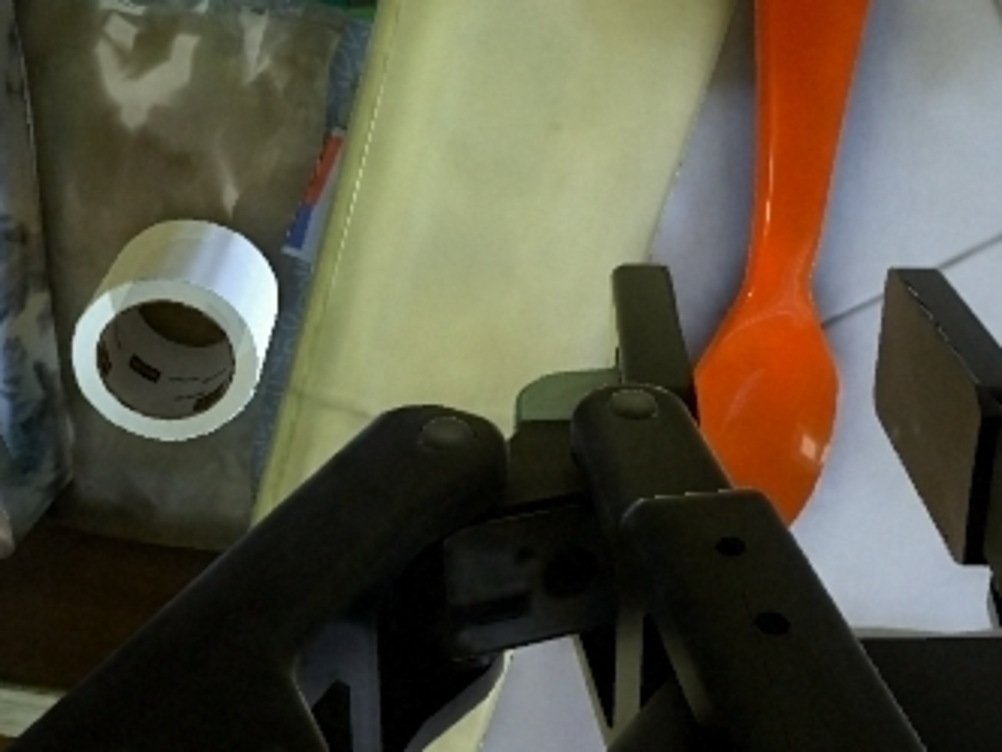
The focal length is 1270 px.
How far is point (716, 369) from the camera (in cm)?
24.0
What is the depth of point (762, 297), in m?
0.232
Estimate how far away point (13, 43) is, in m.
0.399
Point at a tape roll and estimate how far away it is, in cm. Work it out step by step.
Position in the image: (149, 391)
Endpoints: (140, 434), (210, 223)
Span in pixels = √((210 - 140)² + (434 - 223)²) = 222 px
True span ≈ 7.2 cm
Depth = focal length · true span / span in pixels = 1270 · 7.2 / 222 = 41.2 cm
